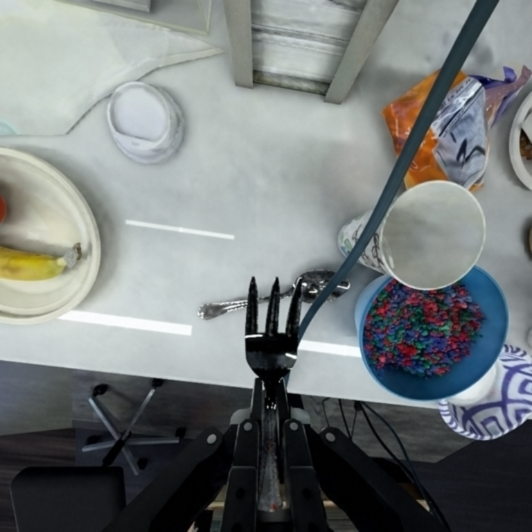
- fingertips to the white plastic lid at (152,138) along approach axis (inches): 3.9
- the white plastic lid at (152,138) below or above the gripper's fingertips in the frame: above
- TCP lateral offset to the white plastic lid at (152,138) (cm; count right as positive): -14.5
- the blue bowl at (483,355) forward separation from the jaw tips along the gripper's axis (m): 0.077
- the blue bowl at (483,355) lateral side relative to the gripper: right
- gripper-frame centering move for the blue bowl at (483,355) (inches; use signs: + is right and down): (10.5, 0.7)
